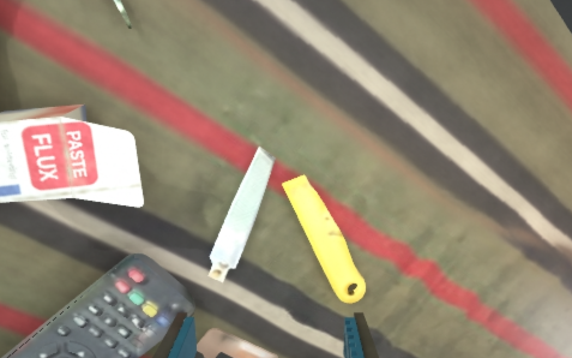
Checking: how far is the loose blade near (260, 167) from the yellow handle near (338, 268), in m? 0.076 meters
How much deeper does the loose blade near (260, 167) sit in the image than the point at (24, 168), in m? It's 0.045 meters farther away.
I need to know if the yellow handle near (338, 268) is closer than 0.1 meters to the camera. no
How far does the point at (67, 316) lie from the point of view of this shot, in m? Maybe 0.197 meters.
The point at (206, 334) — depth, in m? I'd estimate 0.226 meters.
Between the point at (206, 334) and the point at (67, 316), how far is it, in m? I'd say 0.072 meters.
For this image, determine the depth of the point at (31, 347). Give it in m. About 0.198 meters.
